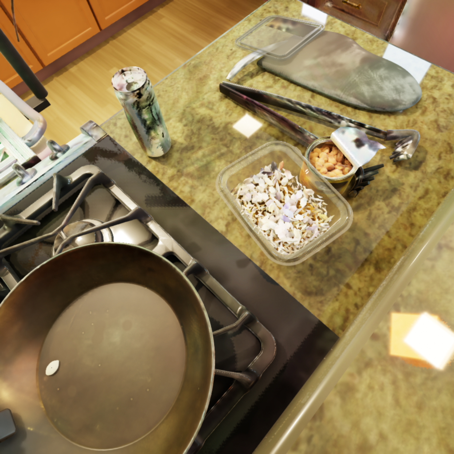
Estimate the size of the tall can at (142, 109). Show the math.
Actual span ≈ 15.3 cm
Edges: (123, 68), (164, 154)
Span in the image = √((164 - 123)² + (154 - 68)²) = 95 px
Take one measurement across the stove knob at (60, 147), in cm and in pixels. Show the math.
Actual span ≈ 3.8 cm
Edges: (50, 150), (69, 146)
Span in the image = √((69 - 50)² + (150 - 146)²) = 19 px
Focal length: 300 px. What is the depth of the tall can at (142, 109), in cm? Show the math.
Depth = focal length · actual span / span in the image = 300 · 15.3 / 95 = 48.3 cm
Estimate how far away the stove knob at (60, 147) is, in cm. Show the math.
Depth = focal length · actual span / span in the image = 300 · 3.8 / 19 = 60.0 cm
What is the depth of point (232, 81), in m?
0.644
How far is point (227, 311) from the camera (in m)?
0.446
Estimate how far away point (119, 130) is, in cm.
60.8
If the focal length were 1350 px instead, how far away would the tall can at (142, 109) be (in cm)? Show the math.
Depth = focal length · actual span / span in the image = 1350 · 15.3 / 95 = 217.4 cm
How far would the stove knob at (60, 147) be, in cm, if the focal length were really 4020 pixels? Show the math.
Depth = focal length · actual span / span in the image = 4020 · 3.8 / 19 = 804.0 cm
